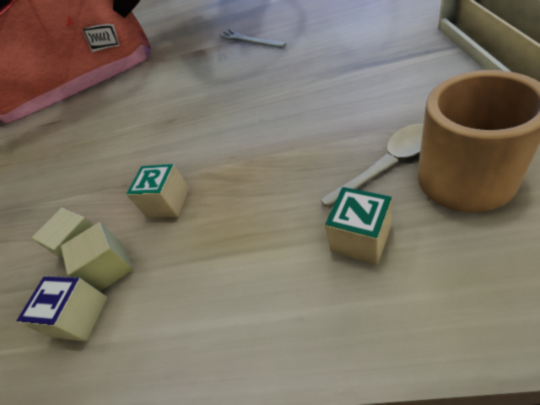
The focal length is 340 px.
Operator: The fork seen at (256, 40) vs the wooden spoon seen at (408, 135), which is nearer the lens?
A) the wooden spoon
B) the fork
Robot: A
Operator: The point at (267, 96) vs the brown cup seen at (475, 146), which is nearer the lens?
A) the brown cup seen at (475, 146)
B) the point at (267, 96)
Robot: A
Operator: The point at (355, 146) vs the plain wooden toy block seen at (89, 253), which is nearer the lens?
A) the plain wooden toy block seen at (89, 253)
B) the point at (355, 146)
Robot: A
